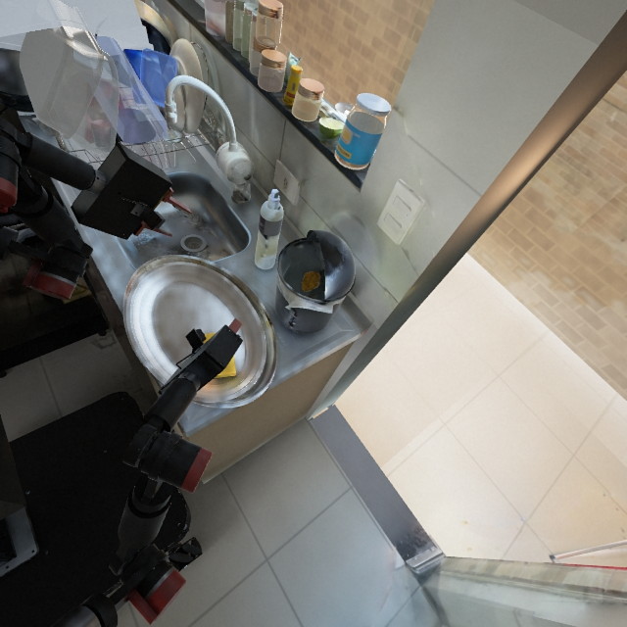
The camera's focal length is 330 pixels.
- Assess if the black stove at [34, 352] is at a larger distance from the camera than the translucent container at [57, 87]. Return a boolean.
- true
- the depth at the stacked jar at [265, 16] (centimeters)? No need to be exact. Answer in a sentence.
- The camera is 82 cm from the stacked jar at [265, 16].
- Camera-to-point [197, 350] range (centimeters)? No need to be exact. Tell me briefly.
- About 60 cm.
